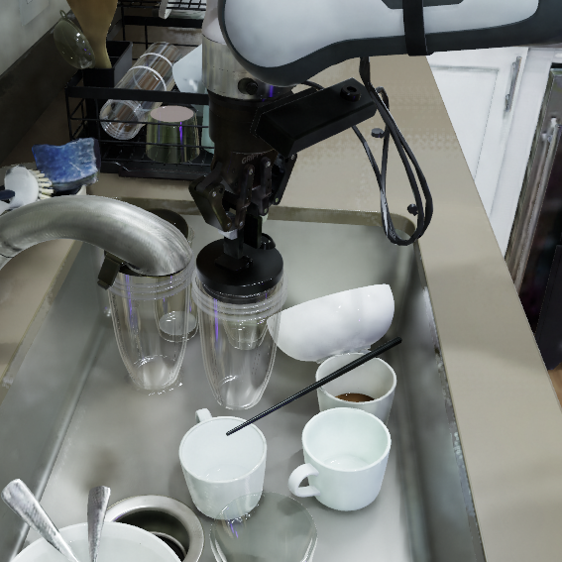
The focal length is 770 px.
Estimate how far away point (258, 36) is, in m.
0.528
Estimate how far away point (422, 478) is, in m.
0.787
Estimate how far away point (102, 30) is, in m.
0.951
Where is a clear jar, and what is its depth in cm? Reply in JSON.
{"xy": [242, 332], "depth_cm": 82.1}
